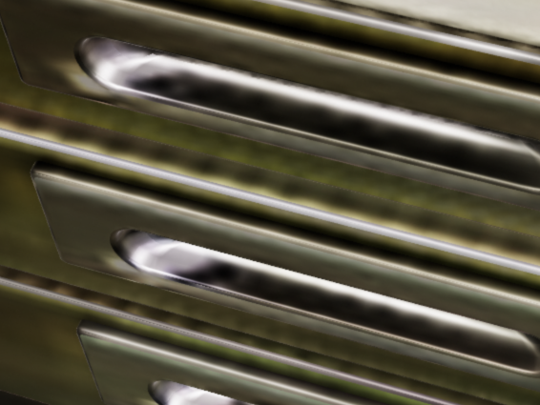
- From this vantage point, how far off is the spot at [112, 332] (centimetres)?
- 75.3 cm
- From this vantage point, how far off is the spot at [395, 332] (centimetres)?
- 68.1 cm
- From this vantage point, how far off is the spot at [93, 32] (centimetres)?
- 61.8 cm
- From this vantage point, how far off is the spot at [10, 329] (centimetres)?
- 78.8 cm
- From this vantage point, how far off is the spot at [411, 246] (centimetres)?
- 64.1 cm
- From this vantage point, how far off is the spot at [426, 303] (centimetres)?
- 65.5 cm
- The spot at [299, 149] closer than 80 cm to the lens? Return a boolean.
- true
- distance the spot at [395, 332] and the spot at [112, 332]
In centimetres, please.
- 12.1 cm
